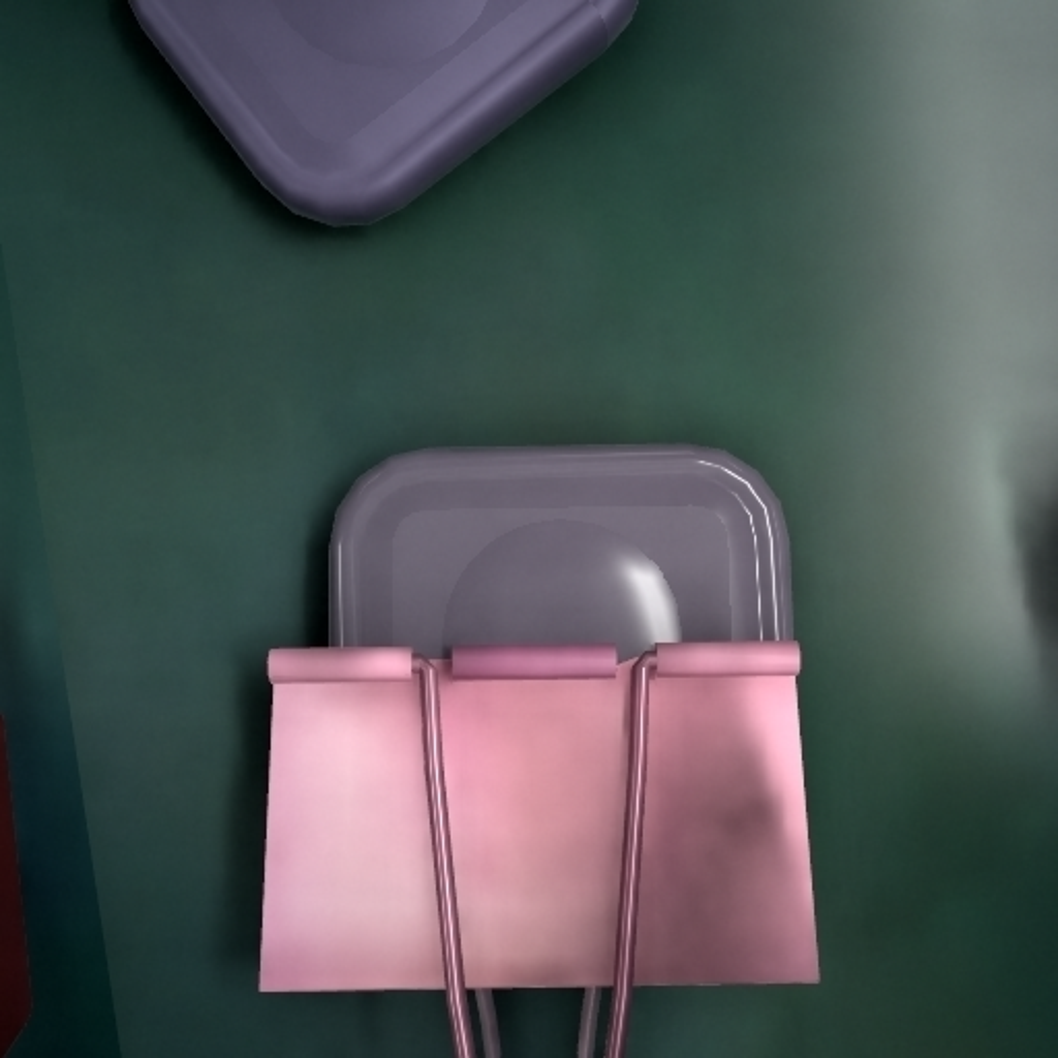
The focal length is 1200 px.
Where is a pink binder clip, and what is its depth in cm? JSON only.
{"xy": [401, 864], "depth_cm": 11.4}
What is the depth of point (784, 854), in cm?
11.4
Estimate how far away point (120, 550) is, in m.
0.13
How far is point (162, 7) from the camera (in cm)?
12.0
